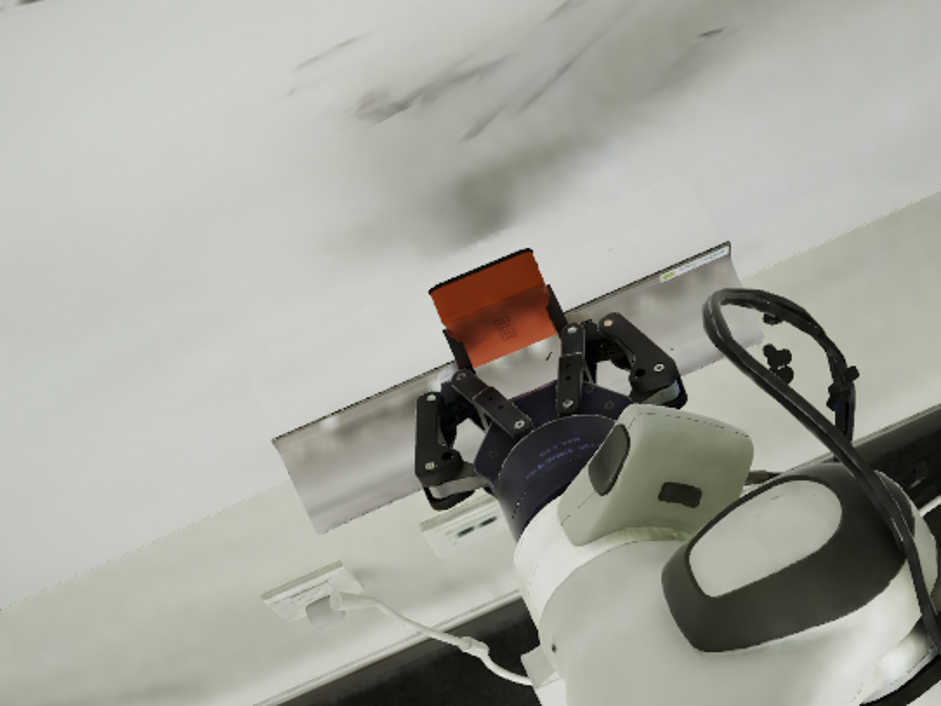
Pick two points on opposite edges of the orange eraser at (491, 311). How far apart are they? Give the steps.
Physical span ≈ 5.5 cm
Edge pixels: (446, 330), (546, 288)
Span in the image = √((546 − 446)² + (330 − 288)²) = 108 px
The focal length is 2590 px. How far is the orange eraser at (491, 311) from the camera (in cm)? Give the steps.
Distance from the camera = focal length × physical span ÷ span in the image = 2590 × 5.5 ÷ 108 = 131.9 cm
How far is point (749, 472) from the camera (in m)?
1.238
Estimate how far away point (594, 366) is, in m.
1.324
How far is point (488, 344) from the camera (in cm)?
136.1
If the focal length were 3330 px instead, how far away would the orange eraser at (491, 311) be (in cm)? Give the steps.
Distance from the camera = focal length × physical span ÷ span in the image = 3330 × 5.5 ÷ 108 = 169.6 cm
